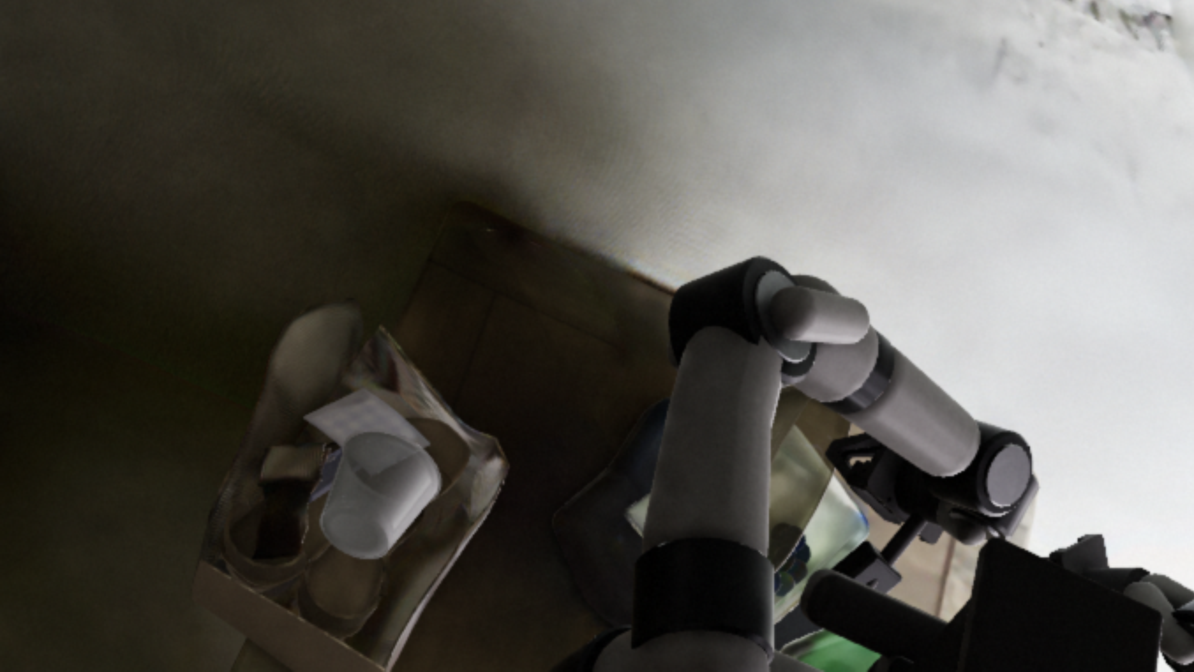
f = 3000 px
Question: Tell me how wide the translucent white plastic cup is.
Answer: 0.08 m.

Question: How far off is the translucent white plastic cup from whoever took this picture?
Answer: 2.40 m.

